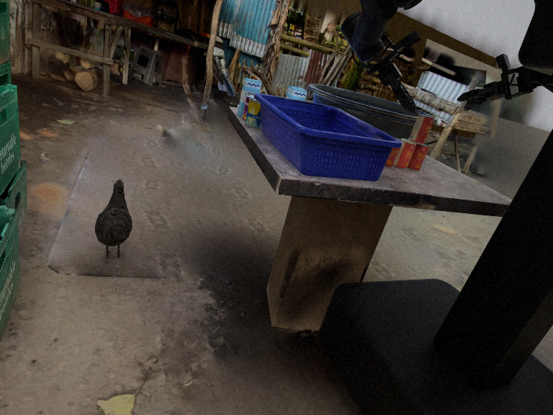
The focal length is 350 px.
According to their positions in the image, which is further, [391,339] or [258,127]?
[258,127]

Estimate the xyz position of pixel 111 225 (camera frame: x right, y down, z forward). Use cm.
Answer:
(-61.9, 6.6, 131.5)

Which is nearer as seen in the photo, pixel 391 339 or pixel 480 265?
pixel 480 265

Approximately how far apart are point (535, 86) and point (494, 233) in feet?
2.378

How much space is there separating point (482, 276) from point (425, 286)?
0.449 meters

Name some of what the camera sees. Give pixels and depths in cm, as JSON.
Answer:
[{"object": "small can", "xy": [418, 130], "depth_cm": 108.8}, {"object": "blue plastic basket", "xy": [299, 127], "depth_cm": 78.0}, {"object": "hen", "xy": [112, 226], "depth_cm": 131.0}]

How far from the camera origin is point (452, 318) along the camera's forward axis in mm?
1031

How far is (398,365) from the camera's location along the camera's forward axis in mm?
970

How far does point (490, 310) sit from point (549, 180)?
0.362 metres

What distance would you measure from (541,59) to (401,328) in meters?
0.825

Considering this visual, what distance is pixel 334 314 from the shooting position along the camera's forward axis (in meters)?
1.212

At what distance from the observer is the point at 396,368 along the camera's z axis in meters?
0.959

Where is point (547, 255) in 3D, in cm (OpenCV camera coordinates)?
(62.9, 11.1, 81.1)

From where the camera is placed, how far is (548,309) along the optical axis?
2.819 ft

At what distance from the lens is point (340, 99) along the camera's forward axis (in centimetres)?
118.8

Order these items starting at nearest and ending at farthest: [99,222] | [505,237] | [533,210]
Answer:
[533,210], [505,237], [99,222]

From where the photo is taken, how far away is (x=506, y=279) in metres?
0.894

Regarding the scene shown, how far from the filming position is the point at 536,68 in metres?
0.876
